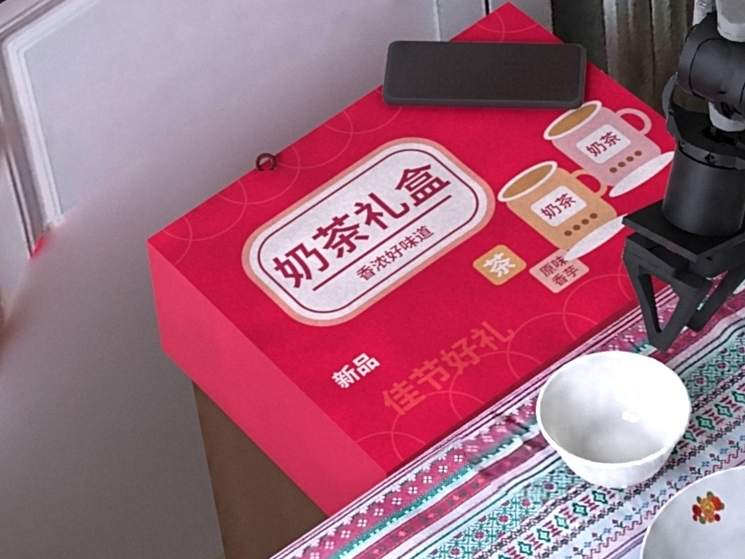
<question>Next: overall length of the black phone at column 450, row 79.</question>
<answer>0.17m or so.</answer>
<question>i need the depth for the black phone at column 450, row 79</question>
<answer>Around 2.66m.</answer>
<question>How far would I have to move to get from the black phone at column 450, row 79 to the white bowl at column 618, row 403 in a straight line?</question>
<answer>0.40m or so.</answer>
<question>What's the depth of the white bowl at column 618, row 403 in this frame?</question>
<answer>Roughly 2.35m from the viewpoint.</answer>
